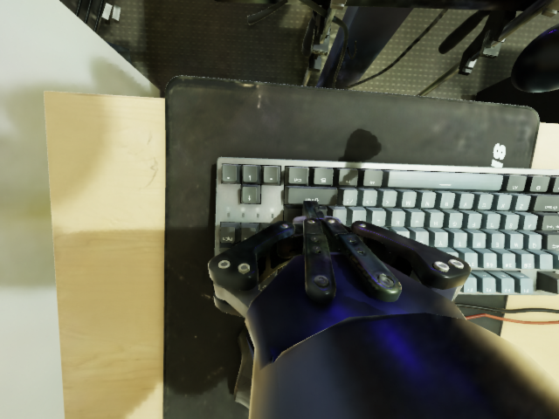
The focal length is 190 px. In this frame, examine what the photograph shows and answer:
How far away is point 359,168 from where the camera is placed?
19.1 cm

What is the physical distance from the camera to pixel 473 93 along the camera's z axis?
0.953 m

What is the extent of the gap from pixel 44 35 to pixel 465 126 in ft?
2.891

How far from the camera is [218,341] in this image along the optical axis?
0.219m

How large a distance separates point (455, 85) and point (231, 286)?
4.636 feet

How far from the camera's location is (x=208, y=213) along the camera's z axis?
0.673 ft

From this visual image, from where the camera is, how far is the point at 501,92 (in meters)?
0.829

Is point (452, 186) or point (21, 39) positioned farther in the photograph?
point (21, 39)

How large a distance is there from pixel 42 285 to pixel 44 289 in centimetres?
1.5

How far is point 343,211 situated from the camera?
0.585ft

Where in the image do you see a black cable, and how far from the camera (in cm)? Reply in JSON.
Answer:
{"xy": [548, 310], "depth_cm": 22.5}

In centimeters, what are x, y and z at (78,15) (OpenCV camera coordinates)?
(-82.8, -79.9, 77.5)

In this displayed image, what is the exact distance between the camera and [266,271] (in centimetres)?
11.3

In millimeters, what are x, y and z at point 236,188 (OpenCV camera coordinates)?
(-42, -21, 184)

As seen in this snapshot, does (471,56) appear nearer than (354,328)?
No

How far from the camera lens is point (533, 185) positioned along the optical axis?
0.184 meters

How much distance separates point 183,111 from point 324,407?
9.32 inches

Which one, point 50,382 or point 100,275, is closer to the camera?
point 100,275
